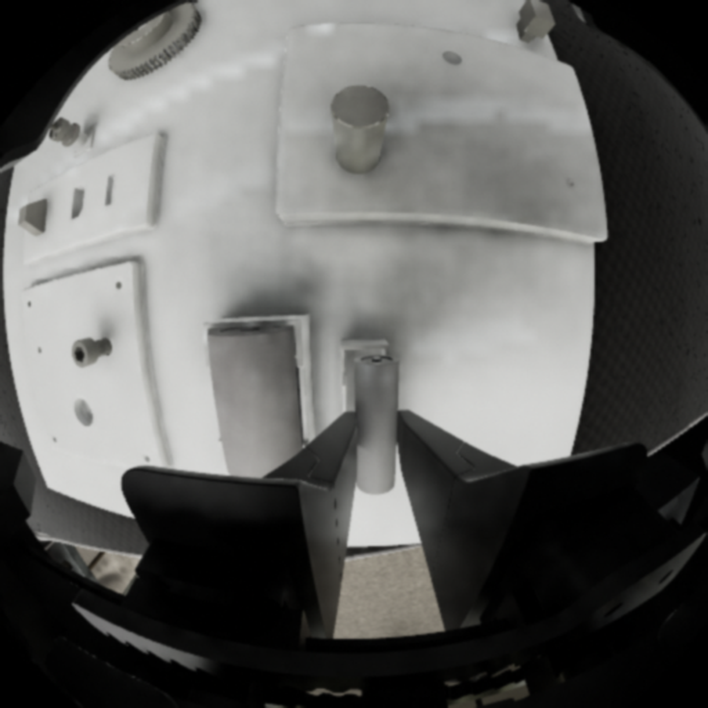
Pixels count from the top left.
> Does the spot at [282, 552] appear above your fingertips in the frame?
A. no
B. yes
A.
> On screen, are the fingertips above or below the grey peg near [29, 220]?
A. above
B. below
B.
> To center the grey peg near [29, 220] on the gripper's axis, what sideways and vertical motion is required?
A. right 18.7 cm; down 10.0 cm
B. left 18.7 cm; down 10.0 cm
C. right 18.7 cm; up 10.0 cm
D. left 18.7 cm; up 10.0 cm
D.
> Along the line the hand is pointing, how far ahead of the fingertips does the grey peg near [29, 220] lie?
1.4 cm
